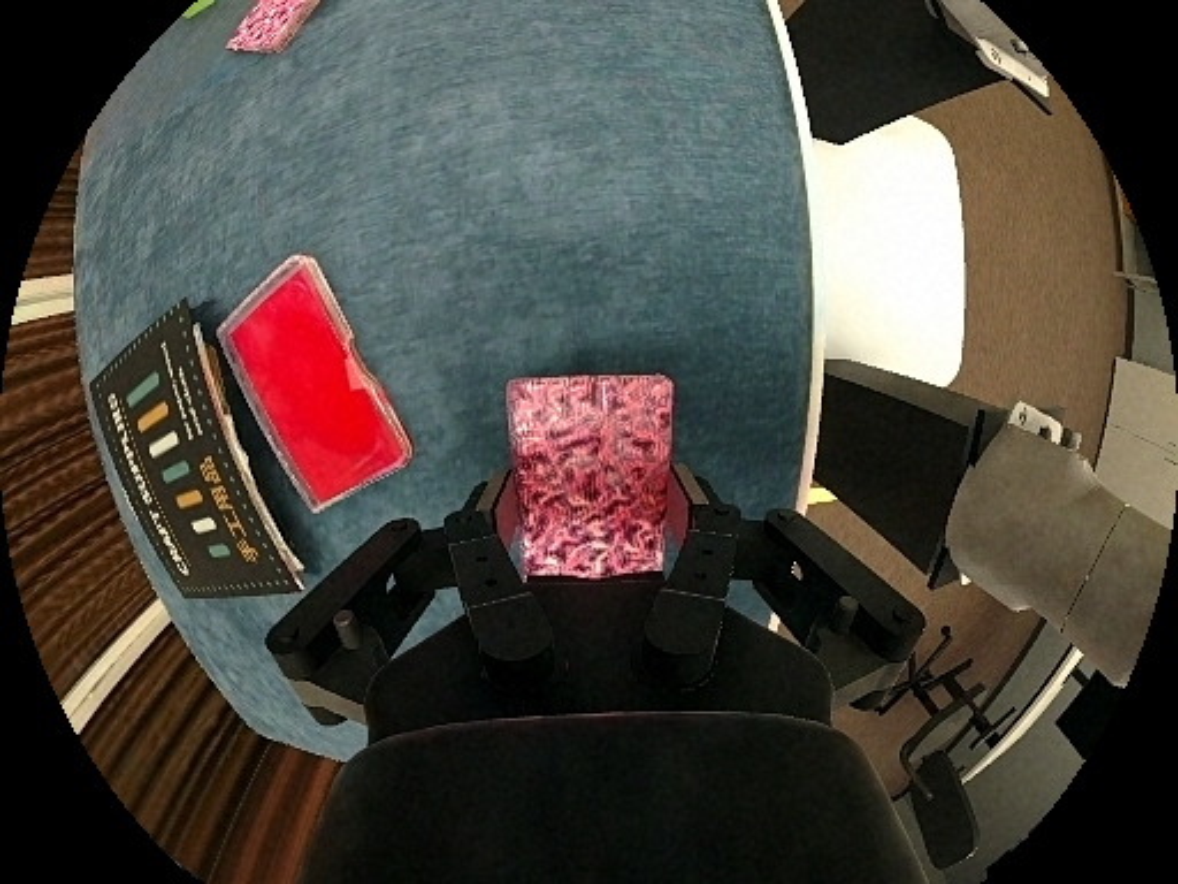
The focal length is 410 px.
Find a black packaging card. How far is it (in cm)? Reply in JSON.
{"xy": [153, 427], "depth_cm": 15.5}
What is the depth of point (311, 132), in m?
0.14
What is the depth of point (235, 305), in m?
0.17
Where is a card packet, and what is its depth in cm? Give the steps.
Location: (594, 496)
Opposite edges: (513, 480), (667, 474)
Apparent size = √((667 − 513)² + (480 − 474)²) = 154 px
True size ≈ 5.7 cm
Distance = focal length × true size ÷ apparent size = 410 × 5.7 ÷ 154 = 15.2 cm
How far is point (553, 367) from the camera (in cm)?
19.4
